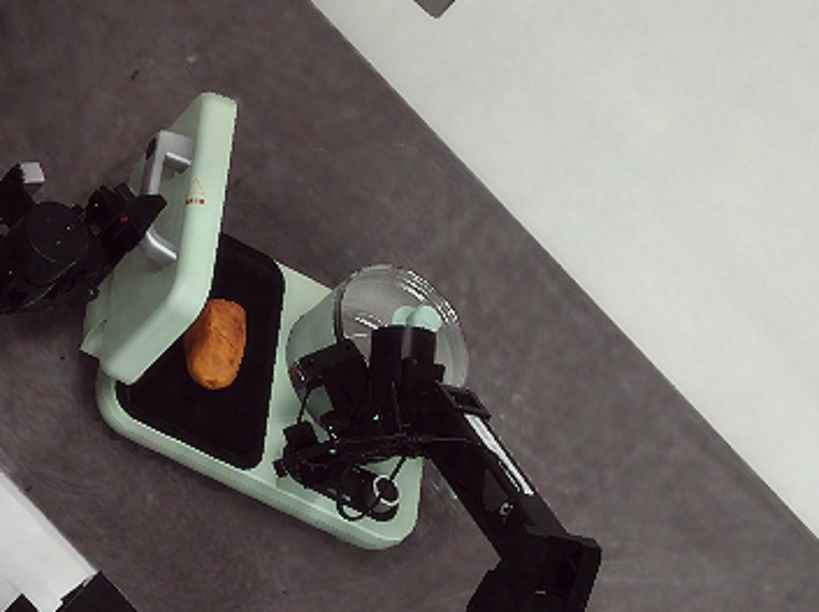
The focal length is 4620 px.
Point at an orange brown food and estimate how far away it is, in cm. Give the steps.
Pixel: (221, 325)
Edges: (214, 299), (214, 388)
Size in pixels = 388 - 299 = 89 px
Physical size ≈ 8.8 cm
Depth = focal length × physical size / size in pixels = 4620 × 8.8 / 89 = 456.8 cm
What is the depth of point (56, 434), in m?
4.372
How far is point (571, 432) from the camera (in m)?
4.818
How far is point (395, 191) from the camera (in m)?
4.809
